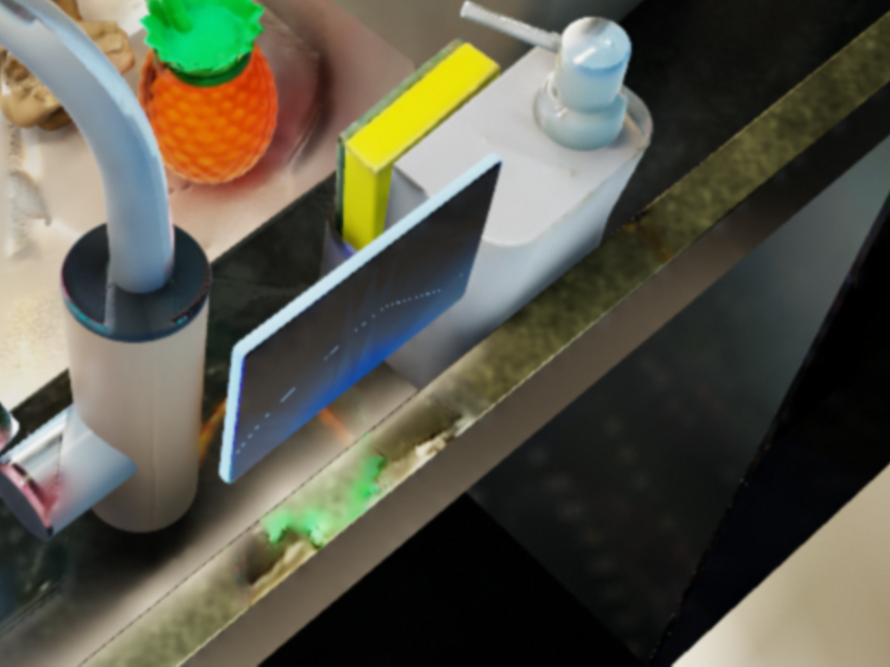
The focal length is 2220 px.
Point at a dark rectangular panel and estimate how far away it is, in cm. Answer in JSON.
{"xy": [338, 314], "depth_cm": 73.3}
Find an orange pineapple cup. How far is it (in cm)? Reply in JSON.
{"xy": [175, 116], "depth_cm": 119.4}
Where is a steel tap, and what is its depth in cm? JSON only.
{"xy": [131, 357], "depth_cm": 84.4}
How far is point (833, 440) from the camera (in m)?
2.037
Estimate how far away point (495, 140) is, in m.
0.924
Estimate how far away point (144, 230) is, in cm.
79.9
